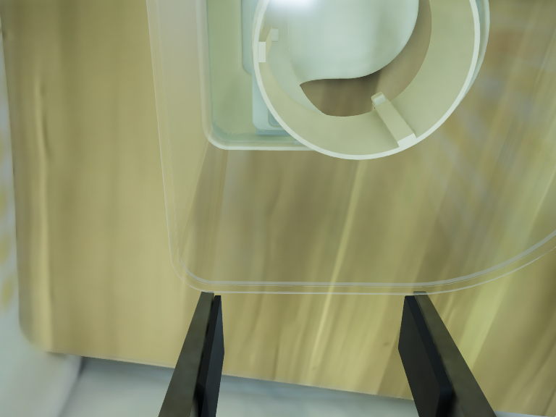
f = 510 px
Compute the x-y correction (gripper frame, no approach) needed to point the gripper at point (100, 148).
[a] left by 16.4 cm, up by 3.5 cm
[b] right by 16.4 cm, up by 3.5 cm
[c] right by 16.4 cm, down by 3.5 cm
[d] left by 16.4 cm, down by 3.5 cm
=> [d] left by 16.4 cm, down by 3.5 cm
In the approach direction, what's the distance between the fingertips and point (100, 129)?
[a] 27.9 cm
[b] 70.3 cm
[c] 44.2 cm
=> [a] 27.9 cm
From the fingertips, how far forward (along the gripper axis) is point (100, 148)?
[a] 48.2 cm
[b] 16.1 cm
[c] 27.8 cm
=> [c] 27.8 cm
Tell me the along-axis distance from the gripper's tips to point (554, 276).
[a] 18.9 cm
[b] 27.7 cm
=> [b] 27.7 cm
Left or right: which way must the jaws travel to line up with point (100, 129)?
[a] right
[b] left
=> [b] left
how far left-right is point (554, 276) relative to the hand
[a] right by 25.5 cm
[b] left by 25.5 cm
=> [a] right by 25.5 cm
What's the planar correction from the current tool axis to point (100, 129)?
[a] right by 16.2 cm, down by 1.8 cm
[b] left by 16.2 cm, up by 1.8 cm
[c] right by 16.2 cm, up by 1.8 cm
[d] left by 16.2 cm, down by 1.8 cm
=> [d] left by 16.2 cm, down by 1.8 cm
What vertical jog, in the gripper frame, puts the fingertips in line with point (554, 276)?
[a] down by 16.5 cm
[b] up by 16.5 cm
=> [a] down by 16.5 cm
